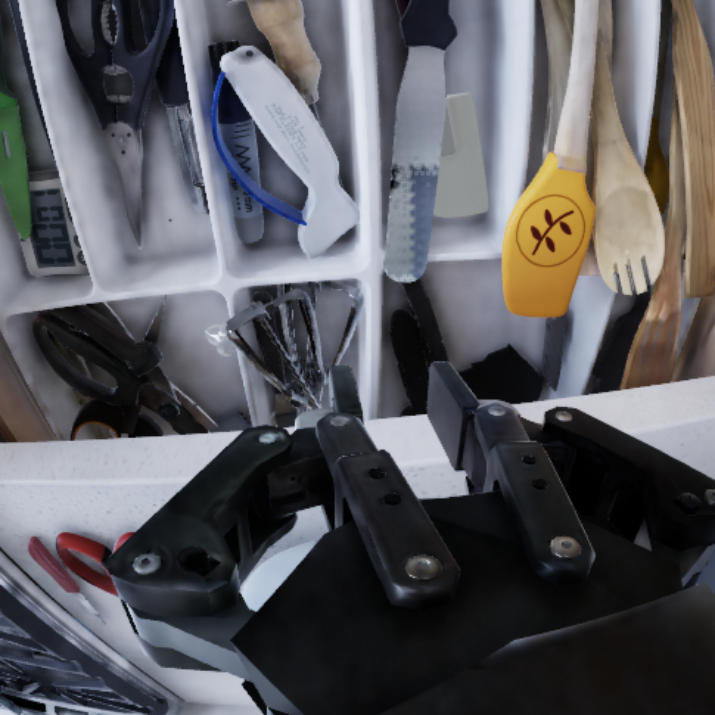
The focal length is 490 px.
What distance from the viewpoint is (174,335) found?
38.2 cm

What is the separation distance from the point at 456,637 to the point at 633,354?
0.356 m

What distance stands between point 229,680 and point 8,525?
1.326ft

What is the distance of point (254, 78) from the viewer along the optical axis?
0.237m

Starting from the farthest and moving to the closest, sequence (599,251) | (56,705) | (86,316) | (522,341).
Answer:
1. (56,705)
2. (522,341)
3. (86,316)
4. (599,251)

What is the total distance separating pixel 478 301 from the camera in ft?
1.279

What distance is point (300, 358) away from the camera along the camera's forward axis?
1.320 feet

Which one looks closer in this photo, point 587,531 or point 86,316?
point 587,531

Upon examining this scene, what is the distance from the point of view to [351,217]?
31.0 centimetres

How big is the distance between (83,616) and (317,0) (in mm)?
569

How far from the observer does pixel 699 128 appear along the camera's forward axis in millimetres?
267

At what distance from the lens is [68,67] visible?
233mm

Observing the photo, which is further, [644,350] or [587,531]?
[644,350]

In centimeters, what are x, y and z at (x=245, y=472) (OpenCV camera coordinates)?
(-2.4, 2.5, 10.4)

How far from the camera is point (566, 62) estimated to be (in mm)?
251

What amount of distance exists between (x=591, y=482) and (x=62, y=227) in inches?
13.74

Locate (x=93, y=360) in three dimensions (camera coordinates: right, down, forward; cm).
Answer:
(-20.9, 0.2, 35.2)
